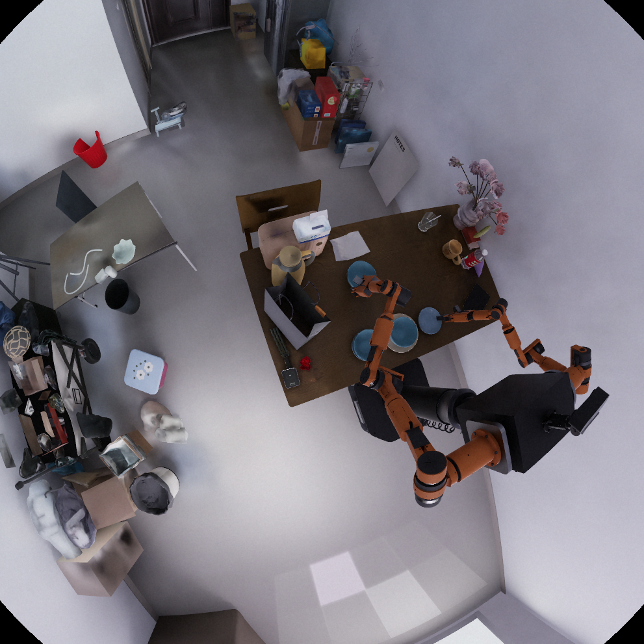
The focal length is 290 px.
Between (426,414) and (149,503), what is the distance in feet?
5.95

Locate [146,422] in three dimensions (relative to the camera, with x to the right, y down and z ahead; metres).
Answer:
(-1.243, 0.708, 1.745)

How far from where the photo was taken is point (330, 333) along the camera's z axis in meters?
1.34

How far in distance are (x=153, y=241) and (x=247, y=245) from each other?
1.921ft

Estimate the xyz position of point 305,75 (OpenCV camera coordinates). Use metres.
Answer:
(-0.138, -2.039, 1.836)

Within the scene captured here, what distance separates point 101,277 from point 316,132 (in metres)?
1.96

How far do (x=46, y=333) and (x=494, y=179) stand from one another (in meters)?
2.58

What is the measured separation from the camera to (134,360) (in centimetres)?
166.7

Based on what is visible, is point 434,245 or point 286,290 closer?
point 286,290

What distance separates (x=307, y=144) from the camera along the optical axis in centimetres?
223.5

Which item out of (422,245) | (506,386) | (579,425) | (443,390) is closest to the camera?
(579,425)

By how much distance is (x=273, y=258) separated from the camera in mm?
1190

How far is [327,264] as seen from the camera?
139.1 cm

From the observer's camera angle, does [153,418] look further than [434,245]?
Yes

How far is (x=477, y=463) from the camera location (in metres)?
0.61

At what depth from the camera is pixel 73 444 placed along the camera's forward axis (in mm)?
1187

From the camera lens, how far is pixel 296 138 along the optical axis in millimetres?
2250

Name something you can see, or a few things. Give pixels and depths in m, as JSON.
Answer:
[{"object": "blue bowl", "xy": [406, 333], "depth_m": 1.383}, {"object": "white tissue pack", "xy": [303, 229], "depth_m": 1.090}, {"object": "black flat case", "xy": [480, 301], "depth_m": 1.492}, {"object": "flower vase", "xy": [474, 206], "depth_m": 1.296}, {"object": "black paper bag", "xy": [300, 302], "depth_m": 1.186}]
